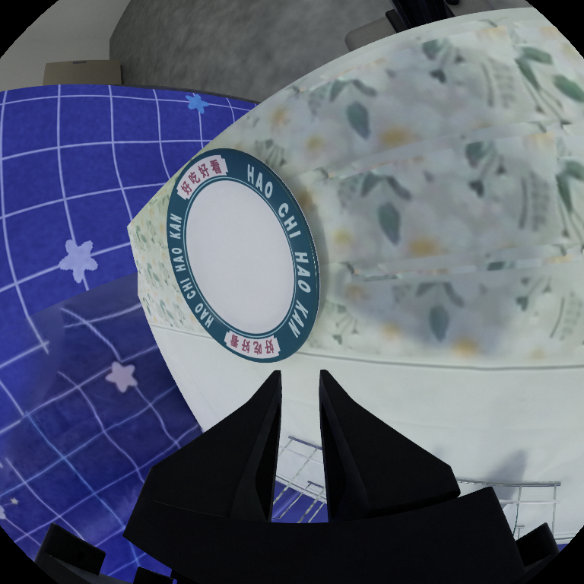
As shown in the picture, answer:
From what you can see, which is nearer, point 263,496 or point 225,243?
point 263,496

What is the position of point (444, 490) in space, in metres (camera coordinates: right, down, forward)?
(0.028, 0.036, 0.031)

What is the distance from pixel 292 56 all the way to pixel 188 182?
1.024 meters

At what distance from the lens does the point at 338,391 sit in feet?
0.269

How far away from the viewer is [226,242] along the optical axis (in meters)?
0.209

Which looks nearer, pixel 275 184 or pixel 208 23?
pixel 275 184

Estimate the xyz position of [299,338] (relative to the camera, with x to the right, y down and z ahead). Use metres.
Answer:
(0.005, 0.032, 0.178)

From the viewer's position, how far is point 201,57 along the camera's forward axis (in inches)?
38.31

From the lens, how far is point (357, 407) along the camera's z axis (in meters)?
0.070

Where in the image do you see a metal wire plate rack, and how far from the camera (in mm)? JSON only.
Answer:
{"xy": [480, 483], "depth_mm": 136}

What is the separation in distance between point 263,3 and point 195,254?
1382mm

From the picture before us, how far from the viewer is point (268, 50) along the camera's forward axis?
77.4 centimetres

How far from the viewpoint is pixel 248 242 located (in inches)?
7.60

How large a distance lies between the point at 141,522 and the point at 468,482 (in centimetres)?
24.9

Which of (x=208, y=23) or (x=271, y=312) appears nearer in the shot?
(x=271, y=312)

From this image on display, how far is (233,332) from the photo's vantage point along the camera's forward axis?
0.239 m

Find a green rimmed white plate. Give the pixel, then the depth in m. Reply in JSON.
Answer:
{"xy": [272, 301], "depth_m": 0.200}

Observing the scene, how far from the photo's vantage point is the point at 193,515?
3.0 centimetres

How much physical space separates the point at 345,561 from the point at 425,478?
21 mm
